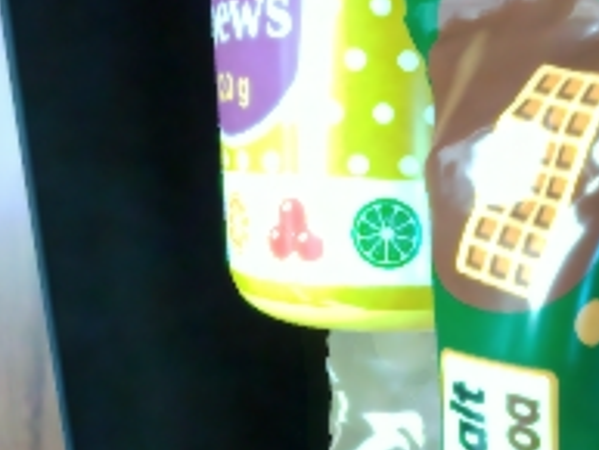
### For my depth test, please say which of the spot at (386,318) and the spot at (550,299) is the farther object.
The spot at (386,318)

### Report the depth value at the spot at (268,423). Round it. Don't use digits.
Eight inches

### Is the spot at (532,122) farther from the camera than the spot at (398,79)? Reply YES or NO.
NO

### please estimate depth for the spot at (370,32)
Round it. Don't use digits.
Five inches

### distance from camera to the spot at (423,302)? Round it. Don't use digits.
Five inches

